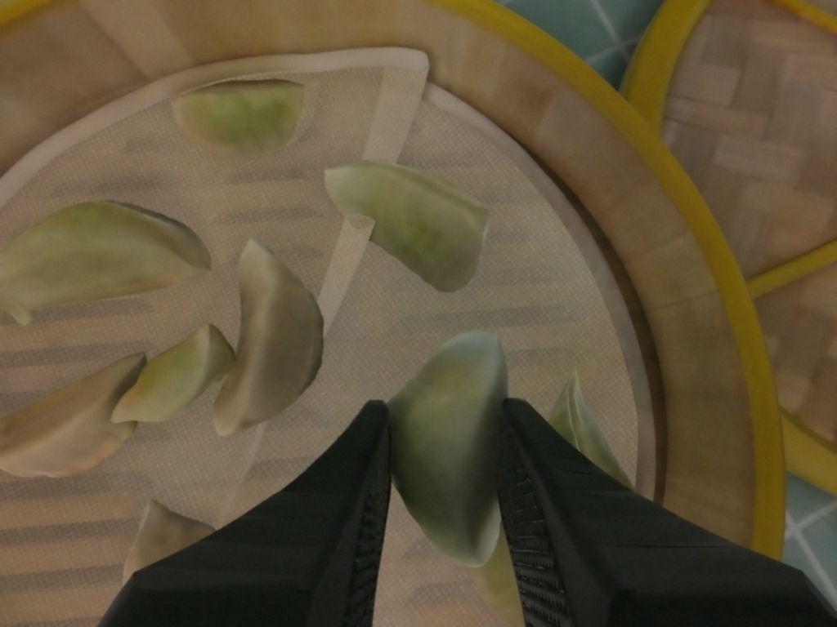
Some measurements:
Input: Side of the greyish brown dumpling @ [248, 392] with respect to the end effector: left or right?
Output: The greyish brown dumpling @ [248, 392]? left.
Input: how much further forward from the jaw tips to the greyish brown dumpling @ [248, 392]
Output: 14 mm ahead.
